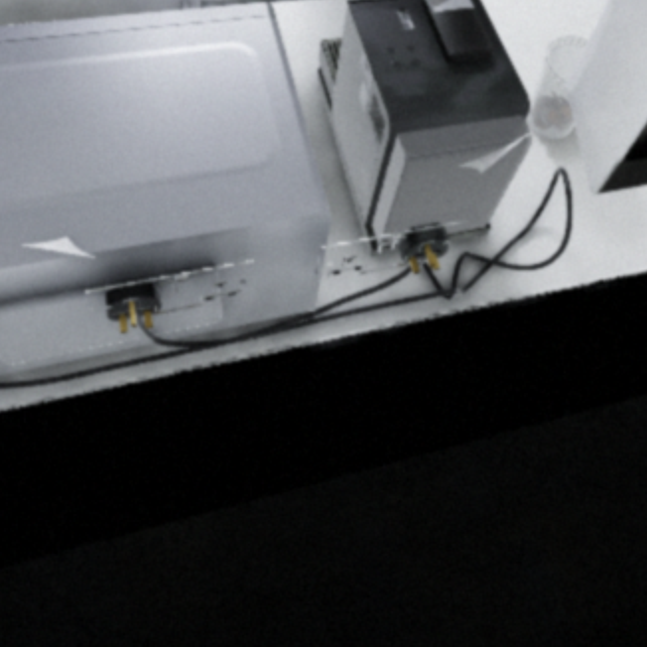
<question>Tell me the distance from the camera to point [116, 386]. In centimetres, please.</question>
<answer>Approximately 86.2 centimeters</answer>
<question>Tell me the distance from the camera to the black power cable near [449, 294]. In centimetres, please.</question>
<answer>Approximately 89.1 centimeters</answer>
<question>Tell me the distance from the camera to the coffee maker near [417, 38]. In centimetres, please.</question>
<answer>Approximately 78.0 centimeters</answer>
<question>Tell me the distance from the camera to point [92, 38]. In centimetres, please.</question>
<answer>Approximately 72.2 centimeters</answer>
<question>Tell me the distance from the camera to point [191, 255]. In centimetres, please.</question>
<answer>Approximately 68.3 centimeters</answer>
